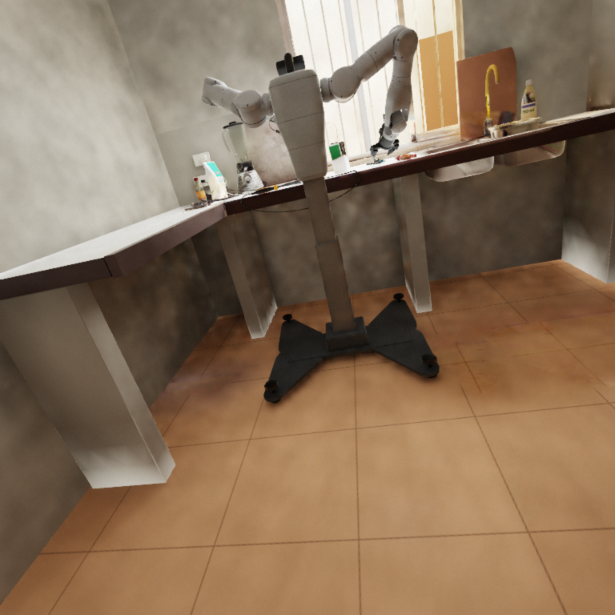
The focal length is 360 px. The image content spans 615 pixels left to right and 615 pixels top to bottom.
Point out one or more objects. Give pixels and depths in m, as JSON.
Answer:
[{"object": "clear blender jar", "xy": [238, 135], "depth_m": 2.262}]

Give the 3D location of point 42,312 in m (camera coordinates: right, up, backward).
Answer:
(-0.835, -0.016, -1.150)

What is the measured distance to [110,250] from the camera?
1163 millimetres

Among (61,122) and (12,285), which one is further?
(61,122)

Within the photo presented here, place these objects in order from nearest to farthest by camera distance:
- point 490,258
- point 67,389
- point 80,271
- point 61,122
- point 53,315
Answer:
1. point 80,271
2. point 53,315
3. point 67,389
4. point 61,122
5. point 490,258

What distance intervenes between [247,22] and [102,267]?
1911 millimetres

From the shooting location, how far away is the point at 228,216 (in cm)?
213.0

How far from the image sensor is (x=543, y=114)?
2165 mm

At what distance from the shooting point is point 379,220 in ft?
8.247

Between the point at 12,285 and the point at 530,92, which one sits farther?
the point at 530,92

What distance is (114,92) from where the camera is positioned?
2.079 m

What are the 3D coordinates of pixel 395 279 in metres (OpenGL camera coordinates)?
(0.644, 0.203, -2.675)

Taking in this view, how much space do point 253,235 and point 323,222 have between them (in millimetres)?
933

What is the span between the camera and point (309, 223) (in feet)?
8.444

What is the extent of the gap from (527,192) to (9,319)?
9.058ft

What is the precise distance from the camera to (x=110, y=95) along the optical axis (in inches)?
80.24

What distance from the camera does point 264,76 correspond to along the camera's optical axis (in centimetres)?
224.2

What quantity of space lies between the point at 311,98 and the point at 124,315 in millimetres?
1358
